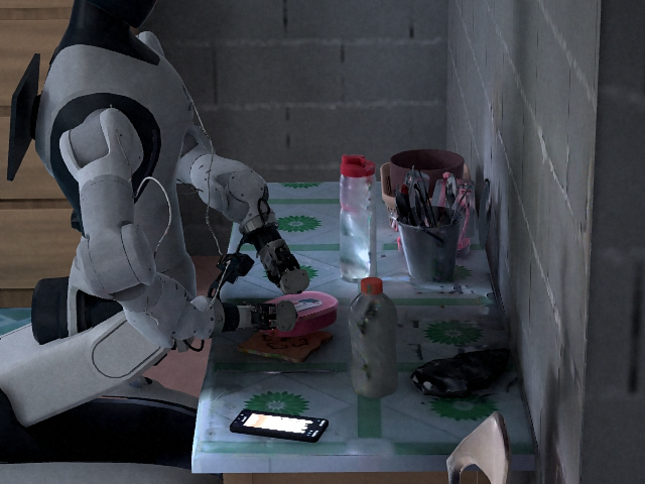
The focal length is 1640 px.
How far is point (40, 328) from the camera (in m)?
3.31
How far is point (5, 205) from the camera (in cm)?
493.9
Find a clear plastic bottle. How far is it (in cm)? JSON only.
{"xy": [376, 361], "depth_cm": 293.2}
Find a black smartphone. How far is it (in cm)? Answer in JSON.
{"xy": [281, 429], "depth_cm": 283.0}
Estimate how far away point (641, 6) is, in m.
2.05
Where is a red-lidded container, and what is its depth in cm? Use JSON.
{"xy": [355, 209], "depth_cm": 344.9}
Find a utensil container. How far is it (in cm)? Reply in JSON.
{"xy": [427, 262], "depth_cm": 348.6}
